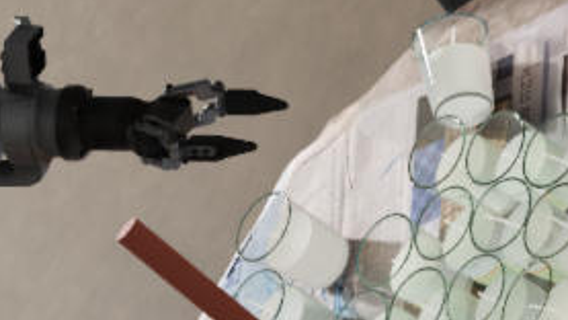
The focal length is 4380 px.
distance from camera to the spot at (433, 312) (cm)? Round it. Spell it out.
Three hundred seventy-one centimetres
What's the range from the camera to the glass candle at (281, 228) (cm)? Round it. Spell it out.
Three hundred ninety-five centimetres
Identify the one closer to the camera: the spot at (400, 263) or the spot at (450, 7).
The spot at (400, 263)
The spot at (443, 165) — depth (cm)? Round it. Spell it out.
Three hundred eighty centimetres
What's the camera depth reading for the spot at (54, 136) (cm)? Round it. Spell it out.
Three hundred ninety-one centimetres
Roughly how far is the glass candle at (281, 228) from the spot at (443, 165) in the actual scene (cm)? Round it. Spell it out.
Twenty-one centimetres
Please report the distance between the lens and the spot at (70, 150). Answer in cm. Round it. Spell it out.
Three hundred ninety-one centimetres
